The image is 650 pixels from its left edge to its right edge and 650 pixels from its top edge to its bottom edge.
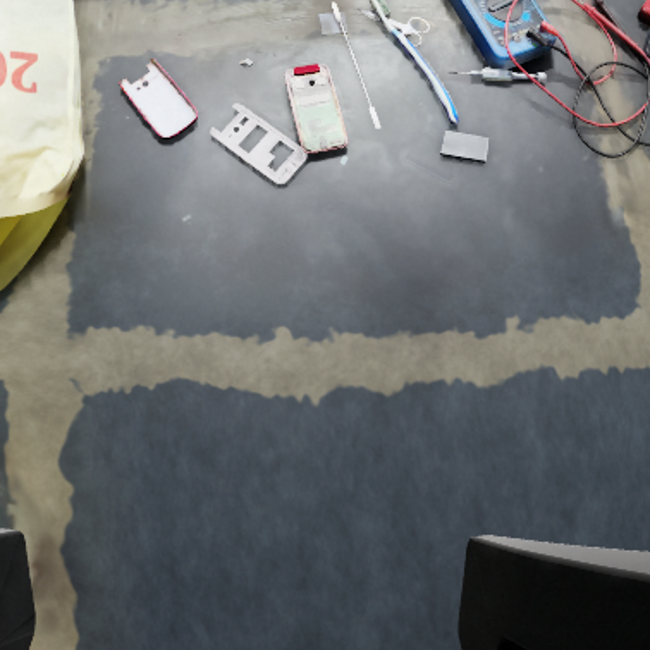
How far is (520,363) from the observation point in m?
0.69

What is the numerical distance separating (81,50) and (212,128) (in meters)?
0.21

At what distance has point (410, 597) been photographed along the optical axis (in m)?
0.65

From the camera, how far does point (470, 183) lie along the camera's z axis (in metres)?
0.73

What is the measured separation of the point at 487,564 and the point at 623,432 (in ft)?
2.25

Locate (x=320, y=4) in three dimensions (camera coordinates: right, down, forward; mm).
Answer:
(-1, -387, 767)

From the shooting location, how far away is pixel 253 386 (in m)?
0.68

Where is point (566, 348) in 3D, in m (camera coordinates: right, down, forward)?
(0.255, 0.029, 0.695)

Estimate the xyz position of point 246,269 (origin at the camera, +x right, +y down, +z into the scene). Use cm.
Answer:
(-8.1, -5.8, 70.4)

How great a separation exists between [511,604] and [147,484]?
64.4 cm

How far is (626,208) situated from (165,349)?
53.2cm

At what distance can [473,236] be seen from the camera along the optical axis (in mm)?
716

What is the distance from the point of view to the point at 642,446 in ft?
2.22

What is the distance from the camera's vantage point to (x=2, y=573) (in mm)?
67

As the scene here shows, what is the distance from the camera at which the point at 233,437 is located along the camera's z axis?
0.67 m

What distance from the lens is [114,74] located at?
0.74 m

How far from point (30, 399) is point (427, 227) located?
0.46 m

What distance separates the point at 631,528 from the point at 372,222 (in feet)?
1.42
